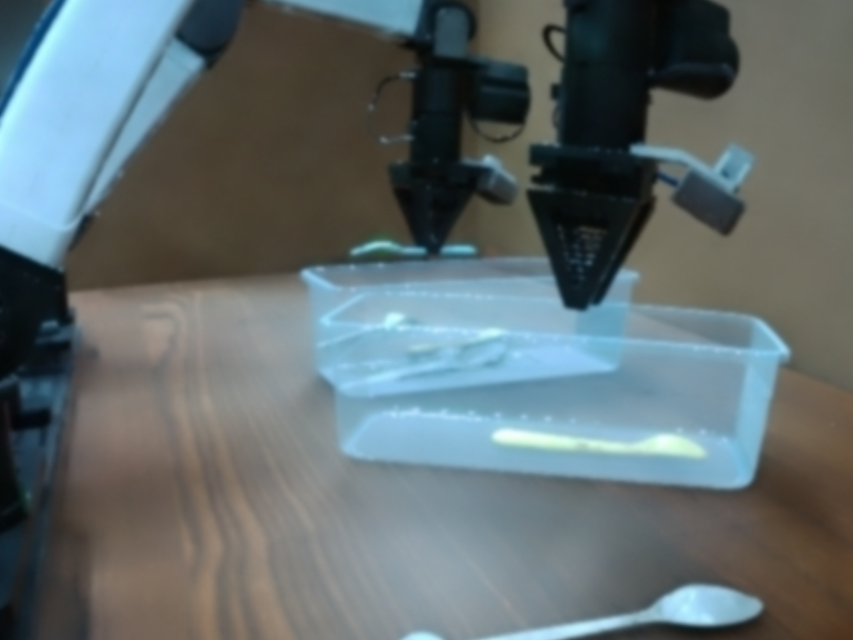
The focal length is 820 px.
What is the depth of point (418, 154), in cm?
84.1
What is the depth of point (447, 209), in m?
0.896
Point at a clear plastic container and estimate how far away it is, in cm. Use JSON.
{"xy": [682, 413], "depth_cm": 51.1}
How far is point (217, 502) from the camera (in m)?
0.508
